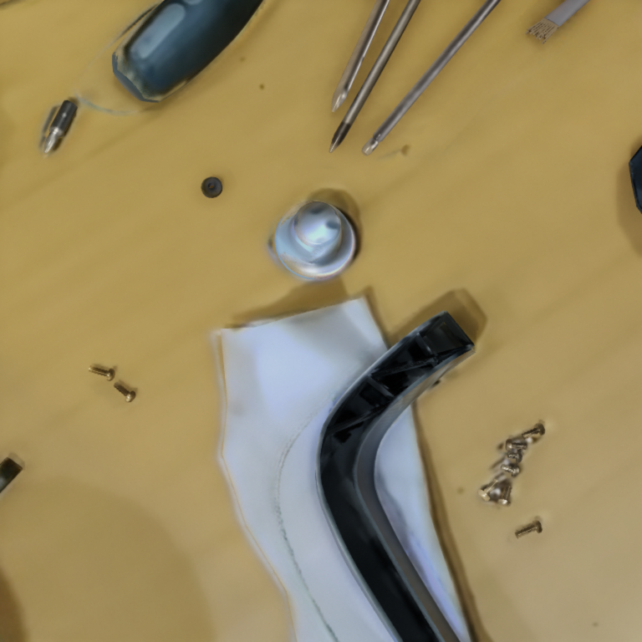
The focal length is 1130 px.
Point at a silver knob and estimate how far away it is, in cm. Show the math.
Location: (324, 252)
Edges: (309, 279), (317, 200)
Apparent size = sqrt((317 - 309)^2 + (279 - 200)^2) = 79 px
Real size: about 3.3 cm
Depth = focal length * real size / apparent size = 1130 * 3.3 / 79 = 47.2 cm
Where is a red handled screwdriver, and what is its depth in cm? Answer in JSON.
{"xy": [390, 47], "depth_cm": 50.2}
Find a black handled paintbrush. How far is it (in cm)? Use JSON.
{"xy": [542, 26], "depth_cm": 50.4}
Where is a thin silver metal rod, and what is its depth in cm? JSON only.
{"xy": [387, 125], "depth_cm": 49.1}
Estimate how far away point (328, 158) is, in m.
0.49
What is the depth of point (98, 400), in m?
0.46
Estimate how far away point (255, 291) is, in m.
0.48
